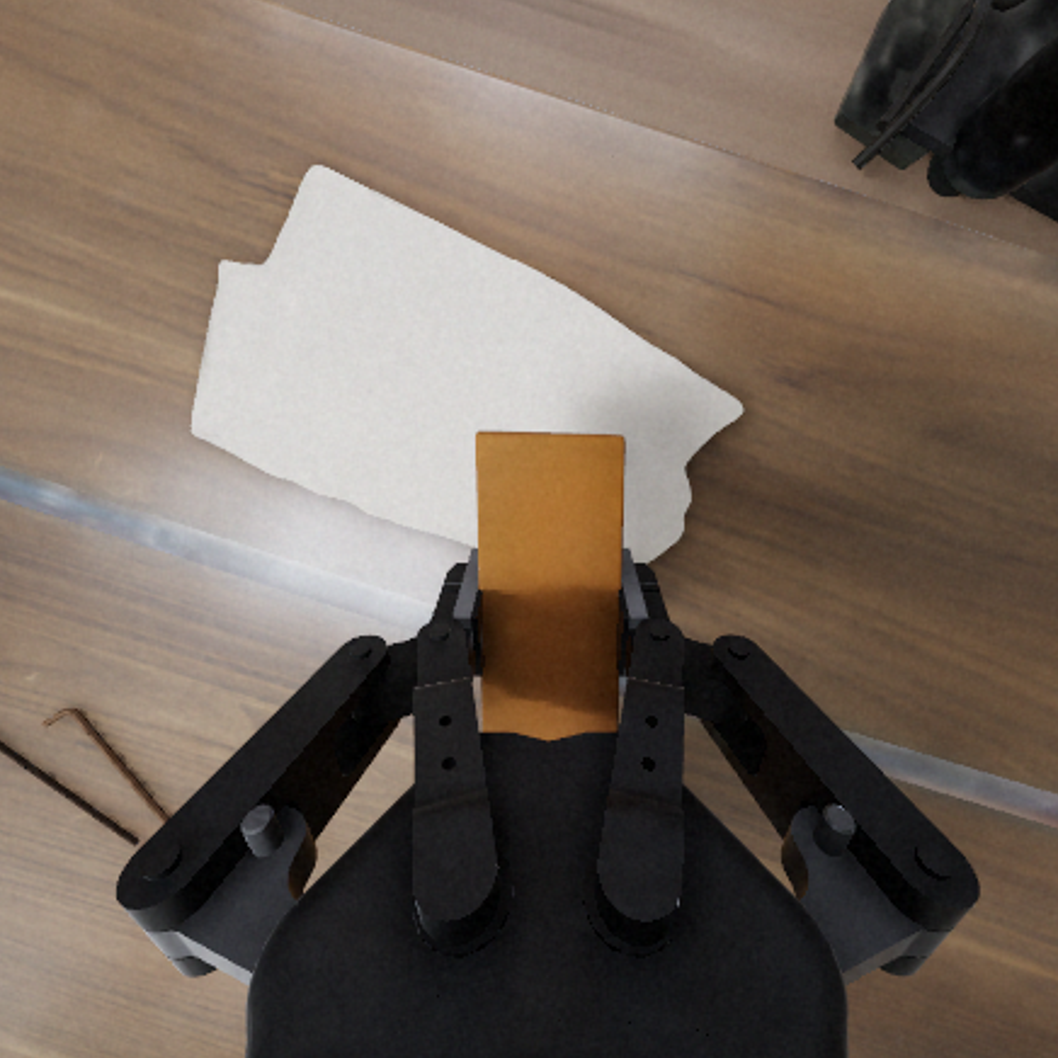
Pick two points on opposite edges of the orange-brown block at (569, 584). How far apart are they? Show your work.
Physical span ≈ 4.1 cm
Endpoints: (478, 584), (620, 584)
Apparent span = 620 - 478 = 142 px
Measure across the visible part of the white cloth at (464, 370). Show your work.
Physical span ≈ 14.3 cm
Endpoints: (390, 518), (519, 262)
Apparent span = sqrt((519 - 390)^2 + (518 - 262)^2) = 287 px
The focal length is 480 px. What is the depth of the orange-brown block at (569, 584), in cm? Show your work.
Depth = focal length * physical span / apparent span = 480 * 4.1 / 142 = 13.9 cm
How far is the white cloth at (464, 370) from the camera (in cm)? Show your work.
Depth = focal length * physical span / apparent span = 480 * 14.3 / 287 = 23.9 cm
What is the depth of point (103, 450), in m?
0.255
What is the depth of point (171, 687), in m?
0.269
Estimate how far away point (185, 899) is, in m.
0.074
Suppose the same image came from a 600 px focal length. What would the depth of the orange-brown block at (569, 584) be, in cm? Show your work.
Depth = focal length * physical span / apparent span = 600 * 4.1 / 142 = 17.3 cm
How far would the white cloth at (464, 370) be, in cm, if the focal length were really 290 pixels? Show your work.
Depth = focal length * physical span / apparent span = 290 * 14.3 / 287 = 14.4 cm
